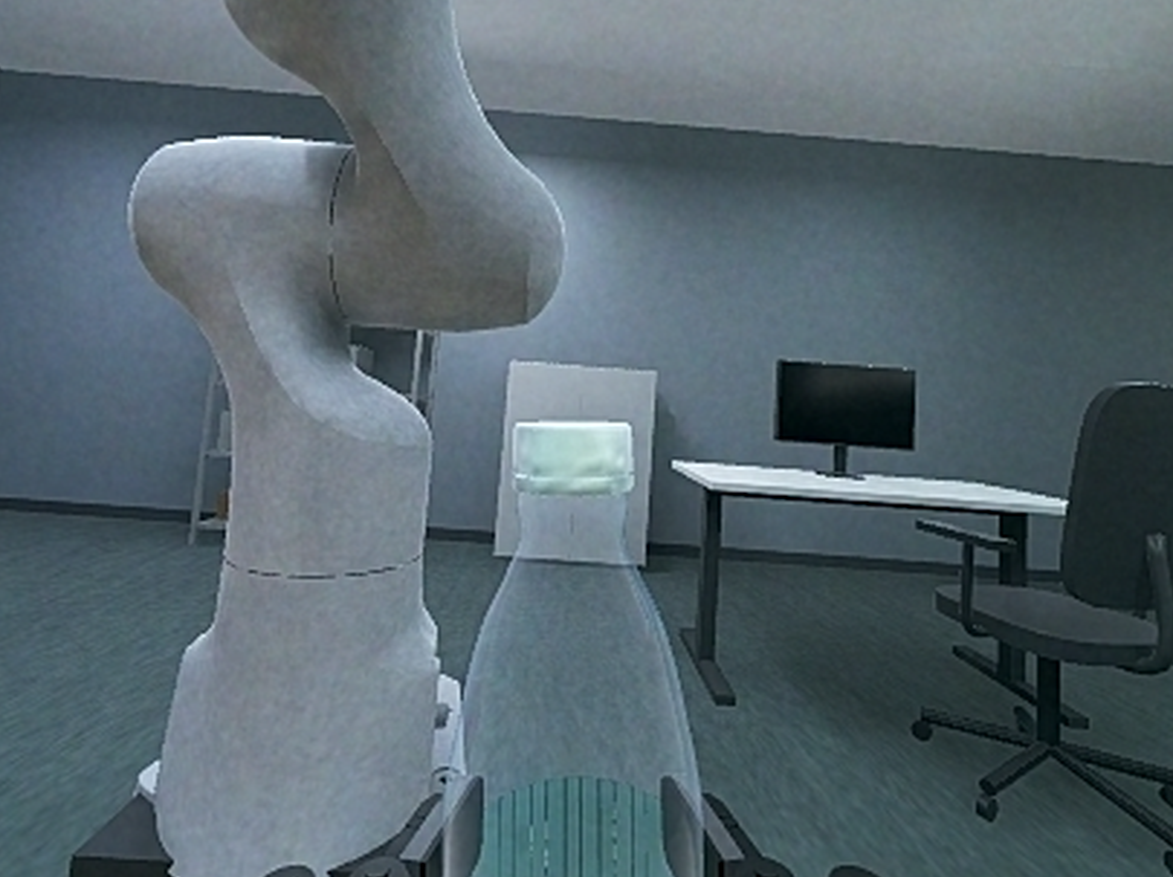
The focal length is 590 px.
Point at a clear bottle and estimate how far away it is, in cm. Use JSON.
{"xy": [577, 667], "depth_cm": 12.9}
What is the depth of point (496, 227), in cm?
32.6
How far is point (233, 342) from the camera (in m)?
0.316
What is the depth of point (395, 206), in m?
0.310
